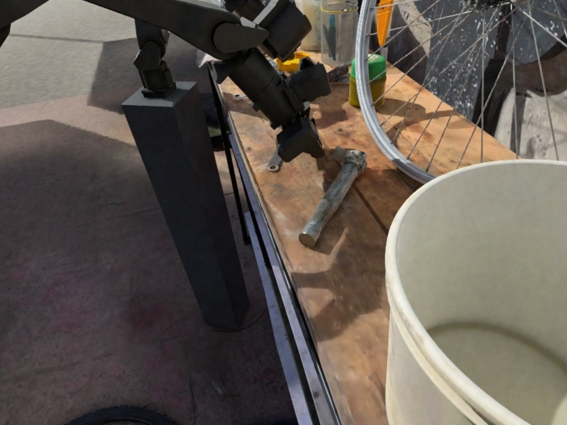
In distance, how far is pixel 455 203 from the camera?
31.0 cm

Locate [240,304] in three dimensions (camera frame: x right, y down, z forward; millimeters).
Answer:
(-170, 363, 1517)

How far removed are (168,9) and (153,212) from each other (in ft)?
5.868

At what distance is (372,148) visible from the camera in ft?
2.293

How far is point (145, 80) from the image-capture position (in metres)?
0.929

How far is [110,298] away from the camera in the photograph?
169.3cm

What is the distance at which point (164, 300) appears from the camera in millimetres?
1668

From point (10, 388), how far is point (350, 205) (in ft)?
5.010

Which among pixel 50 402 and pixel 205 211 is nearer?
pixel 205 211

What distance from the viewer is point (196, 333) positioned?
1.530m

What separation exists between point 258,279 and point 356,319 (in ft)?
4.305

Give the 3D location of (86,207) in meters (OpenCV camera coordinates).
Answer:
(-1.121, -0.026, 2.201)

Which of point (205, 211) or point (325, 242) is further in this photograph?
point (205, 211)

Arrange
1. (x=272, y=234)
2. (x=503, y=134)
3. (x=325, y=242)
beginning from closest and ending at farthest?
(x=325, y=242), (x=272, y=234), (x=503, y=134)

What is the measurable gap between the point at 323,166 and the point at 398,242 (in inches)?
16.87

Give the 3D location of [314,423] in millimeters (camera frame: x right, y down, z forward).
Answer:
(60, 409, 736)

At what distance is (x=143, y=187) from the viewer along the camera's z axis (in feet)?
7.592

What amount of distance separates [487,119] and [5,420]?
1744 mm

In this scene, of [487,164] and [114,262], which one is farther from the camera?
[114,262]

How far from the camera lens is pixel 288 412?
127.8 cm

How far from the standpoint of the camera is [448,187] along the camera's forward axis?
11.66 inches

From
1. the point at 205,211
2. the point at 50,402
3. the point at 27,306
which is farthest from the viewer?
the point at 27,306

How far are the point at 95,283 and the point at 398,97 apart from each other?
1.558 m
